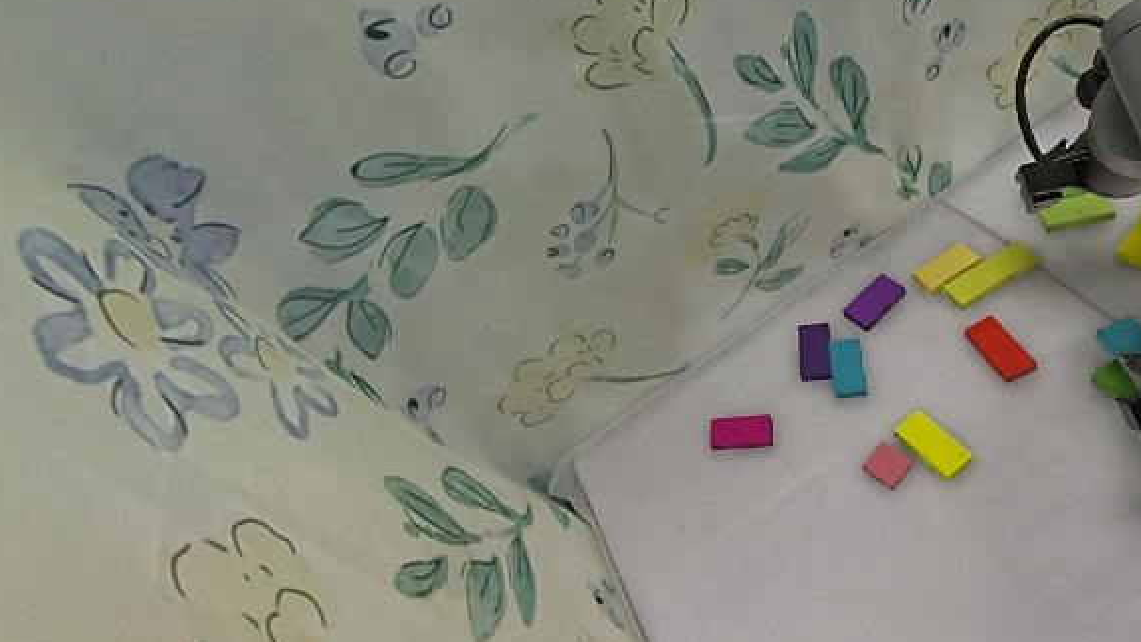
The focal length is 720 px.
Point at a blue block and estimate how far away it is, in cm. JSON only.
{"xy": [840, 363], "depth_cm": 71.4}
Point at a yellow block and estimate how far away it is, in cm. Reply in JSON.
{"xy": [945, 462], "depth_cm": 61.9}
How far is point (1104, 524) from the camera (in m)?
0.560
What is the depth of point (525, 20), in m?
0.487
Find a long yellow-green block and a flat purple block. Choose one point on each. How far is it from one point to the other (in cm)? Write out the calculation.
Long yellow-green block: pixel (995, 278), depth ≈ 70.7 cm
Flat purple block: pixel (876, 308), depth ≈ 73.7 cm
Offset in the image plane ≈ 11.1 cm
Depth offset = 73.7 − 70.7 = 3.0 cm
Distance = √(offset in the image plane² + depth offset²) = √(11.1² + 3.0²) = 11.5 cm
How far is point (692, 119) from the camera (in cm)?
57.4
